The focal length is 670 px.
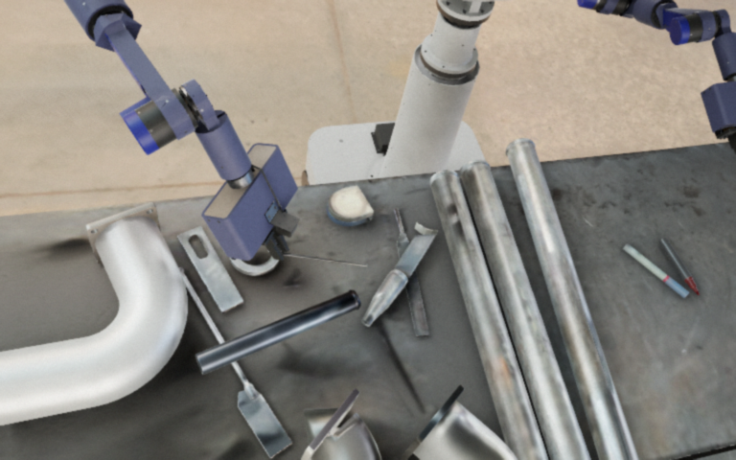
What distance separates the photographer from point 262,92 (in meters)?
2.563

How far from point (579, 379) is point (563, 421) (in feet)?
0.294

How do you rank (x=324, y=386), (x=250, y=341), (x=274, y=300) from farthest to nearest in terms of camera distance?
(x=274, y=300)
(x=324, y=386)
(x=250, y=341)

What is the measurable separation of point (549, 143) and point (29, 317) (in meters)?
2.073

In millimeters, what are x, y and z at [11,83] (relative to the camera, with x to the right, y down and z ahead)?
(-1289, -528, 2421)

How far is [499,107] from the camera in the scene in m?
2.691

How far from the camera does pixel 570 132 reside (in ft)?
8.755

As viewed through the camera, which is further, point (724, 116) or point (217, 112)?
point (724, 116)

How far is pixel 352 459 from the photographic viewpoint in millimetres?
874

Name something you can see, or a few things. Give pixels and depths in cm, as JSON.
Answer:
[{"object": "steel pipe", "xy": [541, 218], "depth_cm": 118.6}, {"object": "long chisel", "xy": [272, 432], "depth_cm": 96.5}]

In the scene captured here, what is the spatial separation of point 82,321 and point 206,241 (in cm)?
22.6

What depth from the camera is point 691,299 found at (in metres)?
1.198

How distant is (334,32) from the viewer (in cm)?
280.4

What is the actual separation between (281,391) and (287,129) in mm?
1603

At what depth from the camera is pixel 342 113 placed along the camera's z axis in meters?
2.559

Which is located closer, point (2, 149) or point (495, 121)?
point (2, 149)

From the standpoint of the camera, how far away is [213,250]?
1113mm

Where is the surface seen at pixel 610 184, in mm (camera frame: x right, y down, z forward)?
(479, -90, 1322)
